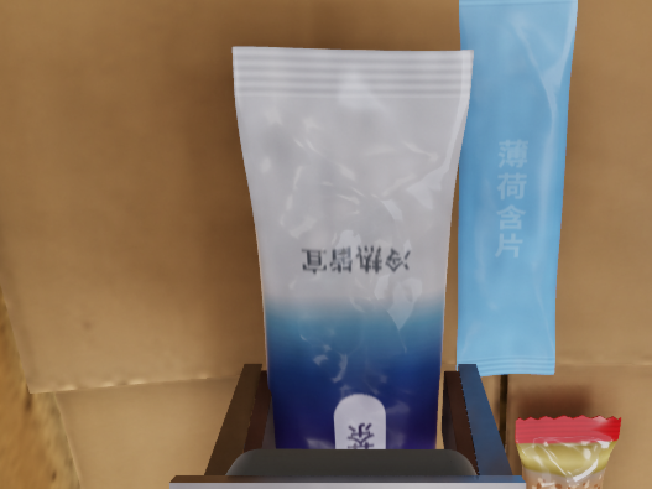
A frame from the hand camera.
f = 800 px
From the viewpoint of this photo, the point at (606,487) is 22.9 cm away.
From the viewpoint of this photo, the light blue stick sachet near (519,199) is 18.3 cm away.
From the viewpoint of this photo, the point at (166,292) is 20.0 cm away.
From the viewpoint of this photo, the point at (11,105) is 18.2 cm away.
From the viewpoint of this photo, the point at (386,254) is 14.2 cm away.
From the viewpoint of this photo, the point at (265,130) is 13.8 cm away.
